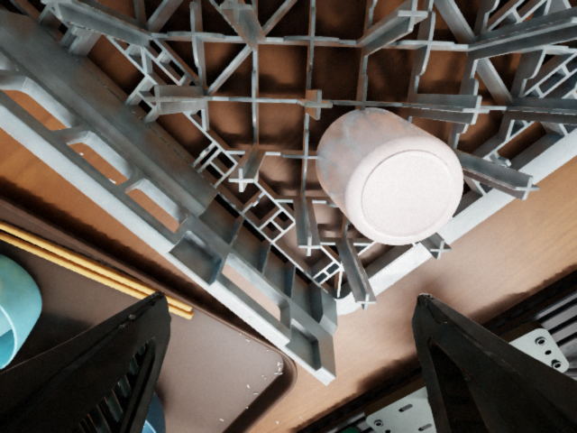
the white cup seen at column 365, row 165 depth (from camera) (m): 0.141
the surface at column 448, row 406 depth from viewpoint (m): 0.075
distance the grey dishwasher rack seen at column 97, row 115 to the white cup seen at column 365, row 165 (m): 0.160
